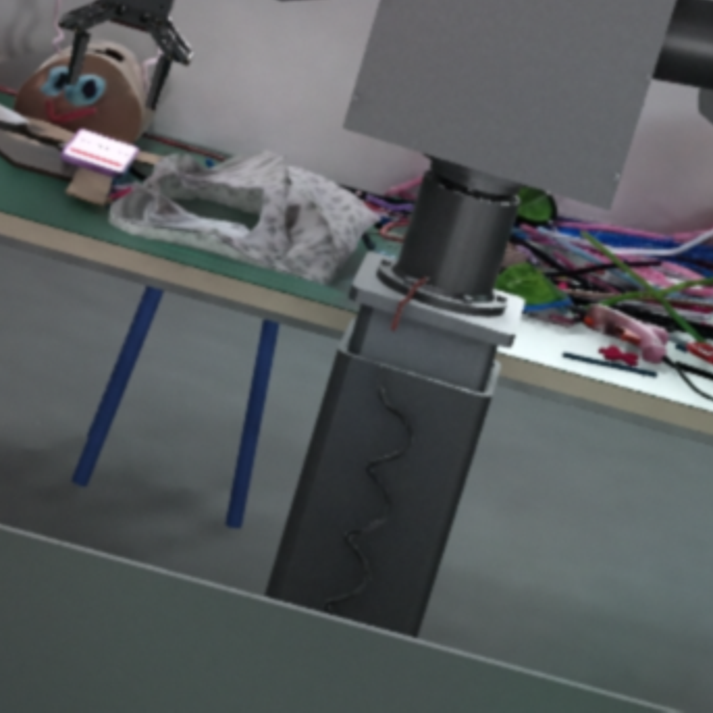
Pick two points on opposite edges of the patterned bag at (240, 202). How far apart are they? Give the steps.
Real size ≈ 25.3 cm
Edges: (147, 178), (361, 234)
Size in the image = √((361 - 147)² + (234 - 178)²) = 221 px
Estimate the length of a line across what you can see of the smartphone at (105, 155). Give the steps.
Real size ≈ 7.6 cm
Edges: (68, 143), (130, 164)
Size in the image = √((130 - 68)² + (164 - 143)²) = 65 px
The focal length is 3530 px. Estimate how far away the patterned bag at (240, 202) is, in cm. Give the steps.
Distance from the camera = focal length · real size / size in the image = 3530 · 25.3 / 221 = 404.1 cm
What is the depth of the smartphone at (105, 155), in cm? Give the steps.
Distance from the camera = focal length · real size / size in the image = 3530 · 7.6 / 65 = 412.7 cm
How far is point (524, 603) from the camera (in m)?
5.485
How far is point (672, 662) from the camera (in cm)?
543.1
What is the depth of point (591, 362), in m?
3.966
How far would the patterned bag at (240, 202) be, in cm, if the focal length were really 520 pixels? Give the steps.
Distance from the camera = focal length · real size / size in the image = 520 · 25.3 / 221 = 59.5 cm
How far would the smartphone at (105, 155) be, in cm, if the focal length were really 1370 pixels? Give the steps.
Distance from the camera = focal length · real size / size in the image = 1370 · 7.6 / 65 = 160.2 cm
